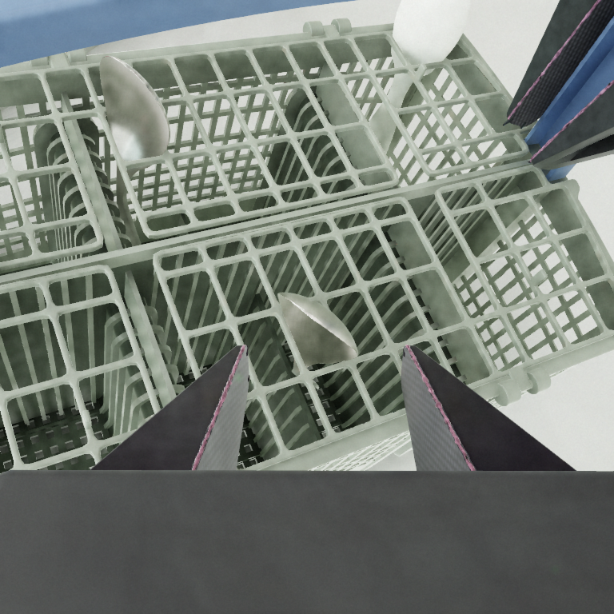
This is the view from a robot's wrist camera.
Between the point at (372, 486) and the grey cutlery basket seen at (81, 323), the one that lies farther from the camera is the grey cutlery basket seen at (81, 323).
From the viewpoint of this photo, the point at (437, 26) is 24.8 cm away.
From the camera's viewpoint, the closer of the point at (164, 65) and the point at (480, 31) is the point at (164, 65).
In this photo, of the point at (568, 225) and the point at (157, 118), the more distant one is the point at (568, 225).
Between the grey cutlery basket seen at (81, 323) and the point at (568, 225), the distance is 17.7 cm.
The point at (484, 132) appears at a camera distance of 27.9 cm.
